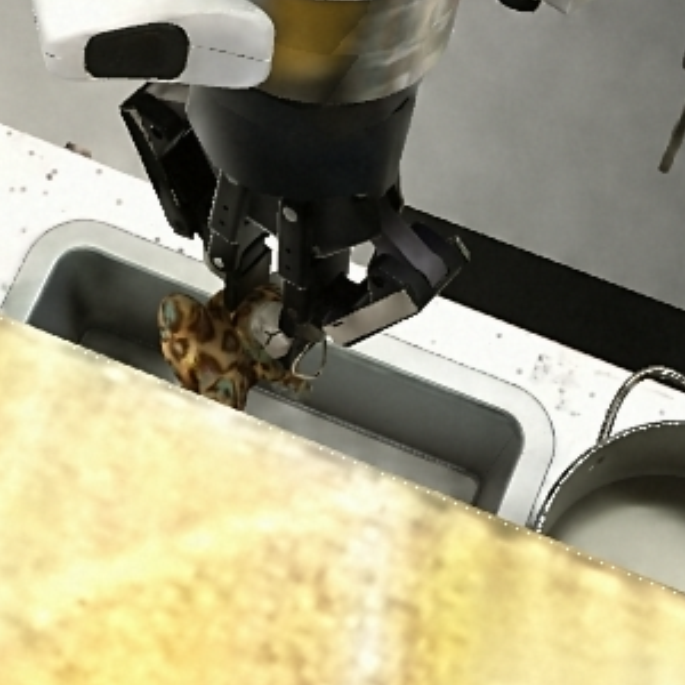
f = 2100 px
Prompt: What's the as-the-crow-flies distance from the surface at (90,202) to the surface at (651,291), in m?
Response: Straight line: 0.71 meters.

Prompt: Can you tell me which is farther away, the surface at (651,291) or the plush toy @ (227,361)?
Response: That would be the surface at (651,291).

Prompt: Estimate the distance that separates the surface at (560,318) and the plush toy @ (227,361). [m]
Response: I'd say 0.78 meters.

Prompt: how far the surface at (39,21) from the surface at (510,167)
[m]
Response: They're about 1.02 meters apart.

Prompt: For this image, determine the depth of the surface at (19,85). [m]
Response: Estimated at 1.63 meters.

